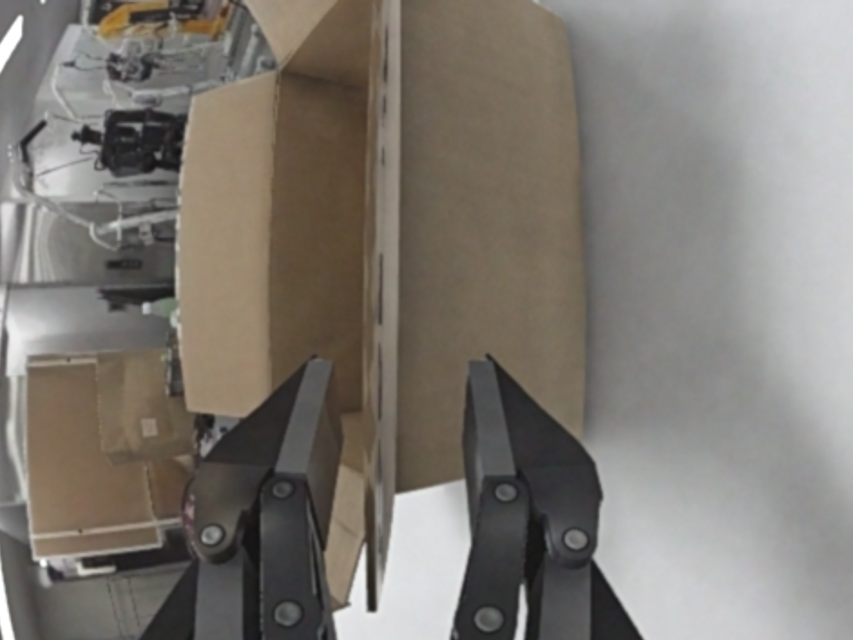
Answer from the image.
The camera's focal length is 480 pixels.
The point at (453, 408) closer than 0.1 m to the fingertips? True or false?
True.
Please estimate how far the point at (846, 37) lies ahead of the gripper tips along its pointing axis.
0.047 m.
How far should you strafe to line up with the point at (214, 298)?
0.120 m left.
If the end effector travels 0.2 m straight along where it's pointed, does it stop short of the point at (214, 298)? True or false?
False.
Can you confirm the point at (846, 37) lies to the right of the end effector? True or false?
True.
